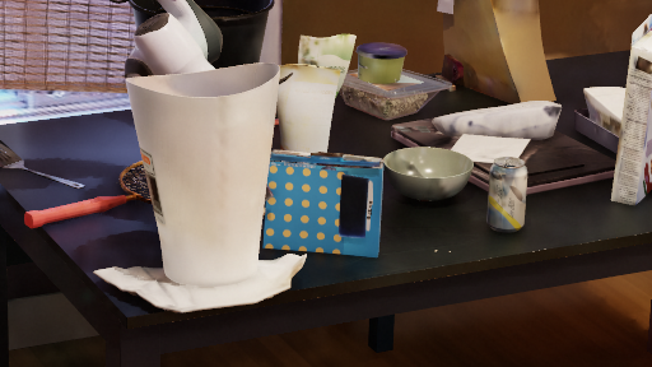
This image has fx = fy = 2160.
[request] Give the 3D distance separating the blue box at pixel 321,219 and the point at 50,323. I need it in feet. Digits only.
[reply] 5.1
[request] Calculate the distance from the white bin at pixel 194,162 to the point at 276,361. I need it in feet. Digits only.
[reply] 5.6
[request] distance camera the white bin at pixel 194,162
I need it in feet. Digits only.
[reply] 11.1
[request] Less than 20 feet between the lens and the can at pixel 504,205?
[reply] Yep
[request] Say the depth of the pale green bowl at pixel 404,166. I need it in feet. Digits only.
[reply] 13.1
